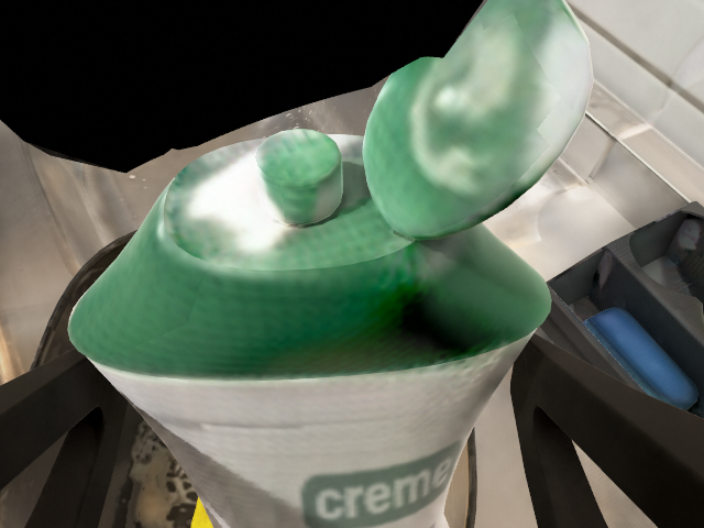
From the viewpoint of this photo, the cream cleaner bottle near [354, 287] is 8 cm away.
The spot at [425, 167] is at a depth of 8 cm.
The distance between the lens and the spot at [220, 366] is 9 cm.
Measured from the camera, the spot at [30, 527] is 11 cm away.
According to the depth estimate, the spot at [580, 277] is 51 cm from the camera.
